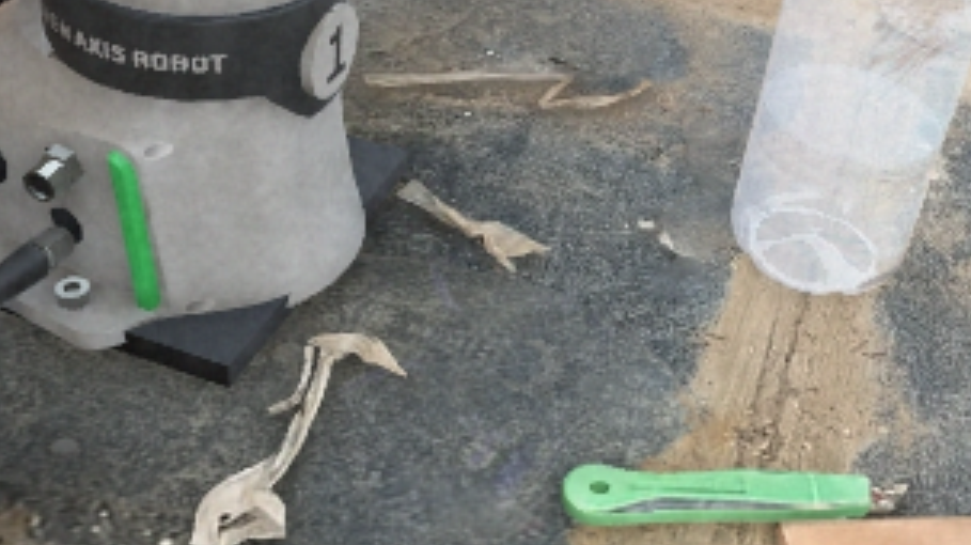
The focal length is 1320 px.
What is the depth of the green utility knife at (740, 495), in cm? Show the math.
Real size ≈ 14.3 cm
Endpoints: (560, 495), (903, 495)
Size in pixels = 903 - 560 = 343 px
Distance from the camera = focal length × real size / size in pixels = 1320 × 14.3 / 343 = 55.0 cm
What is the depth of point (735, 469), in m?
0.54
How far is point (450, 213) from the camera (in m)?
0.66
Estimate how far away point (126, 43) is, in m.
0.49
